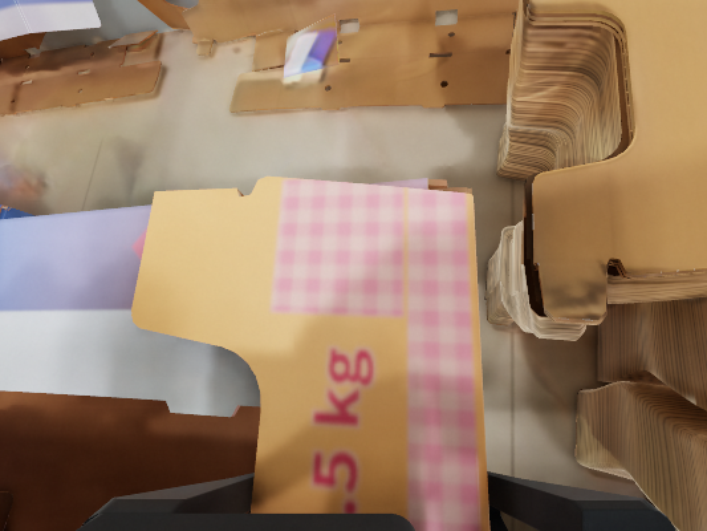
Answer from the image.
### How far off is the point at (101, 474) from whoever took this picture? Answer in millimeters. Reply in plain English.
The point at (101, 474) appears at a camera distance of 255mm.

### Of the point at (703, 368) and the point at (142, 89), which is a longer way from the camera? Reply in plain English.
Between the point at (703, 368) and the point at (142, 89), the greater distance from the camera belongs to the point at (142, 89).

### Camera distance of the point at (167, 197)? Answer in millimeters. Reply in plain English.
The point at (167, 197) appears at a camera distance of 161mm.

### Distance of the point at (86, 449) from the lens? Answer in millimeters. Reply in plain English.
The distance between the camera and the point at (86, 449) comes out to 264mm.

